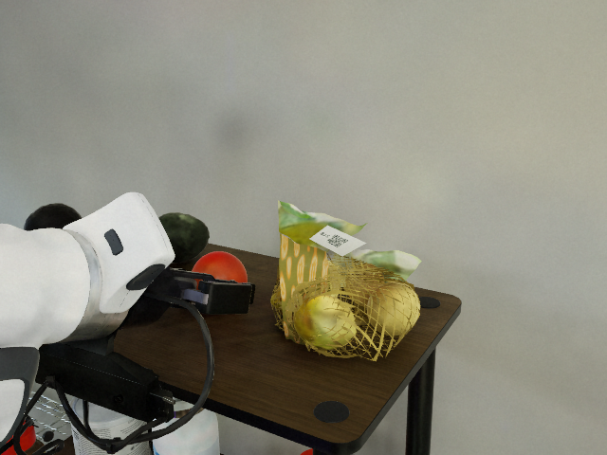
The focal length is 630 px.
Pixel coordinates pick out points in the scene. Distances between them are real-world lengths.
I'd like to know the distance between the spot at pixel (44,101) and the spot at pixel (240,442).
~70.5 cm.
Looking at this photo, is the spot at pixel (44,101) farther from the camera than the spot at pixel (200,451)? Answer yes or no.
Yes.
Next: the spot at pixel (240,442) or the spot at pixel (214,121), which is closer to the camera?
The spot at pixel (214,121).
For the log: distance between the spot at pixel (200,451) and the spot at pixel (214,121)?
~47.9 cm.
